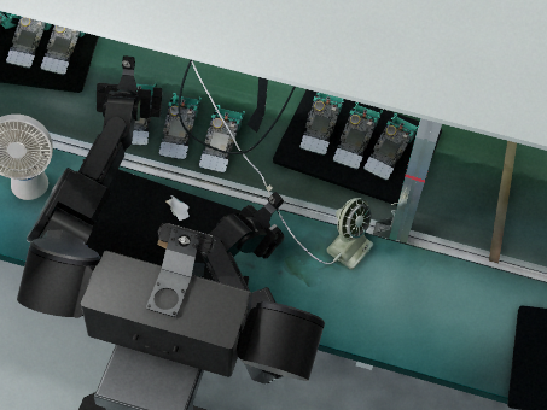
<question>Tell me: point [424, 302] or point [45, 367], which is nearer the camera? Answer in JSON.</question>
<answer>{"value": "point [424, 302]"}</answer>
<question>The board located at [27, 25] — depth, in m? Answer in JSON.</question>
<answer>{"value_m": 2.62}</answer>
<question>the depth at point [0, 54], in m? Answer in JSON.</question>
<answer>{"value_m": 2.61}</answer>
